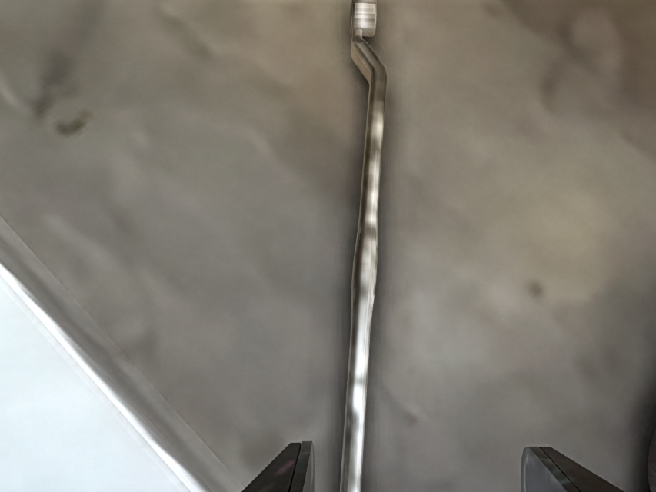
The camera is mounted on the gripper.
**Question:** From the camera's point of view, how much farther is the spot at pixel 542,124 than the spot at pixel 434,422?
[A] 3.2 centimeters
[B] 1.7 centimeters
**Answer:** A

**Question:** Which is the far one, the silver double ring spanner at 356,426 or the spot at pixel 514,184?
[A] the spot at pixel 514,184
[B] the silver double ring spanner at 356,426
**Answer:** A

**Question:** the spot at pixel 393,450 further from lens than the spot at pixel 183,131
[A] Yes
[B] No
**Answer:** B

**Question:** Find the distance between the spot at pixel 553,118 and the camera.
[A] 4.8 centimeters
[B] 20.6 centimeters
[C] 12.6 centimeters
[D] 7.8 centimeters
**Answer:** B

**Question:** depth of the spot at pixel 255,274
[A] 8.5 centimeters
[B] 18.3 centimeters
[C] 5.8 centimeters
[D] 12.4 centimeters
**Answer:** B

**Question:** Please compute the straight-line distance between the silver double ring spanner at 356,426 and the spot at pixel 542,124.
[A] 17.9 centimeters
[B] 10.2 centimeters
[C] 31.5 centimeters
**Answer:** B

